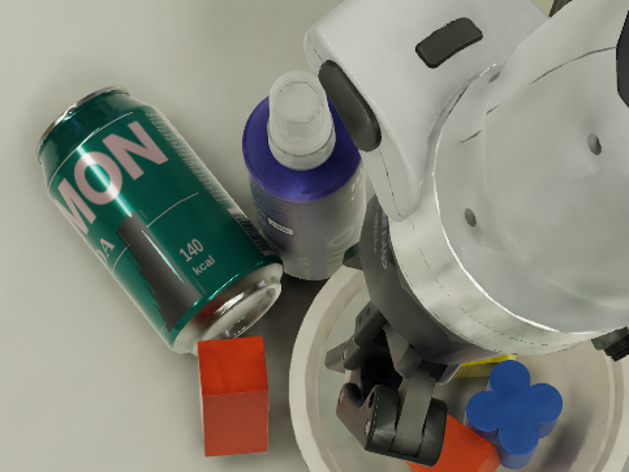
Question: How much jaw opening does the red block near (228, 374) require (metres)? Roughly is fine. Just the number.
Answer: 0.03

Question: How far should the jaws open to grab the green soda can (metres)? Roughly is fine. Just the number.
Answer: 0.06

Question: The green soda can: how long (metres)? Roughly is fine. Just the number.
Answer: 0.13

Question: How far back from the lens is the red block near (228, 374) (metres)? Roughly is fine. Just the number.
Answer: 0.90

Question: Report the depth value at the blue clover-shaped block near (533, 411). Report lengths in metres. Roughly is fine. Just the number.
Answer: 0.91

